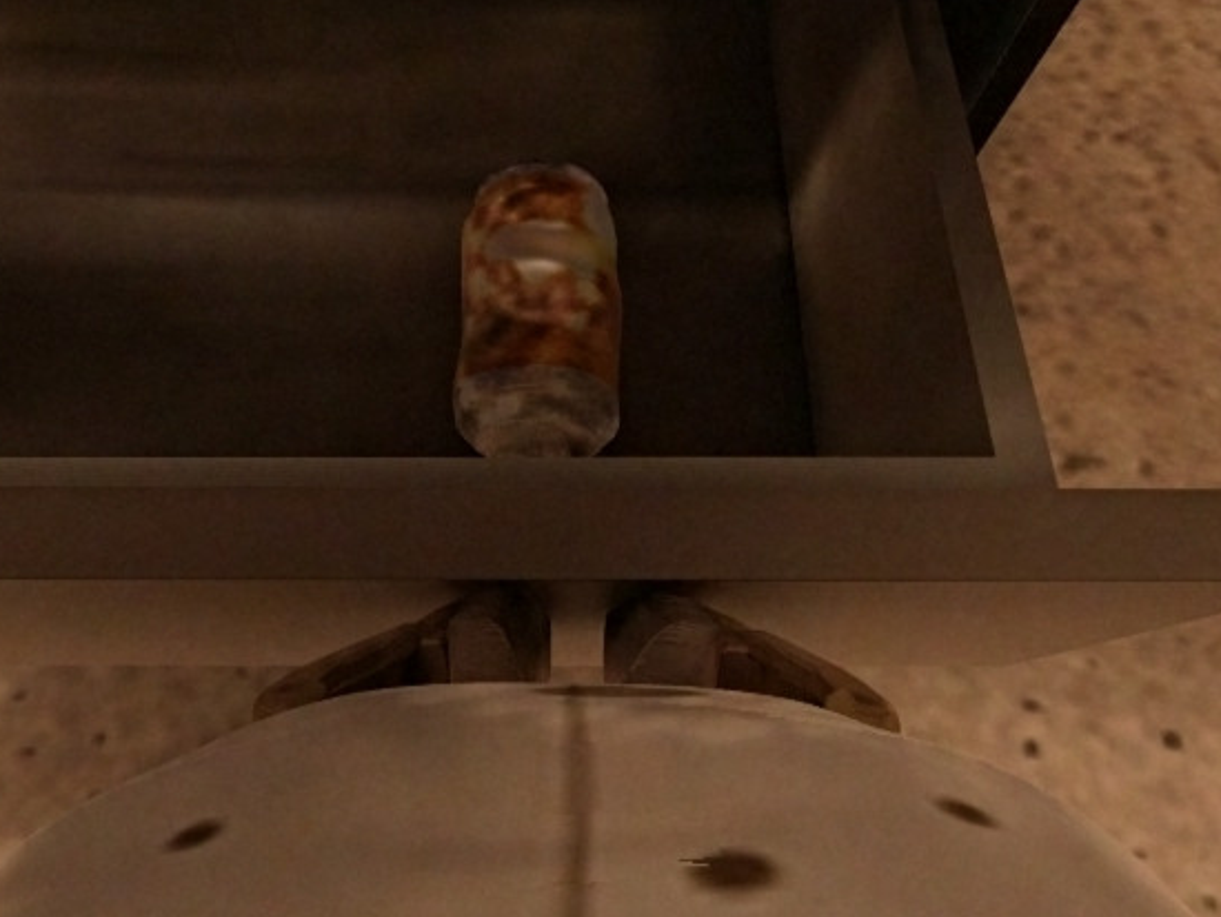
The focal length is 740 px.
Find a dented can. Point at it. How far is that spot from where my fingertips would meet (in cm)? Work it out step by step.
Where the fingertips would meet: at (576, 646), depth ≈ 17.8 cm
Dented can: at (540, 349), depth ≈ 25.4 cm
Ahead = object depth − fingertip depth = 25.4 − 17.8 = 7.6 cm
Right of the fingertips ≈ -1.2 cm
Down from the fingertips ≈ -8.2 cm
Distance = √(ahead² + right² + down²) = √(7.6² + (-1.2)² + (-8.2)²) = 11.2 cm
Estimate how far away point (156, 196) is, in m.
0.354
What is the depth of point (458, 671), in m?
0.098
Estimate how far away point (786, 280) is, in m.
0.334
